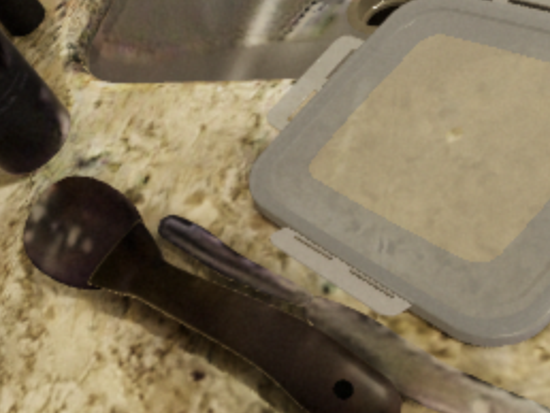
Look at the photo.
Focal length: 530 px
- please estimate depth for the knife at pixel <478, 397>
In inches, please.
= 8.7
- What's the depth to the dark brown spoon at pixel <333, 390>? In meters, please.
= 0.223
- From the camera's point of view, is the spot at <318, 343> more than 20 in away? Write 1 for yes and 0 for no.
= 0
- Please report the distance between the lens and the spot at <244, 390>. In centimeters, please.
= 25.1
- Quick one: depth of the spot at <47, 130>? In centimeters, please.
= 37.5
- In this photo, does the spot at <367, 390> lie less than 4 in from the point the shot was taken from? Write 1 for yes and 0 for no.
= 0
